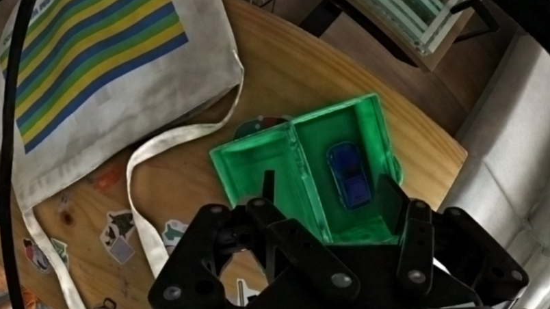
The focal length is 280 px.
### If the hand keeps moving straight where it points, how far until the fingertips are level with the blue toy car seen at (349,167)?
around 8 centimeters

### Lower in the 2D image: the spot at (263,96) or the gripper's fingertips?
the gripper's fingertips

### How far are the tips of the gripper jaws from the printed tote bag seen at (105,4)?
around 30 centimeters

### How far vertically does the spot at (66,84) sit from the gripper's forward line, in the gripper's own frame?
up: 7 centimeters

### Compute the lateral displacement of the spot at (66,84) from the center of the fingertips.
left: 26 centimeters

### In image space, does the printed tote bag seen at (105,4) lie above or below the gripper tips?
above

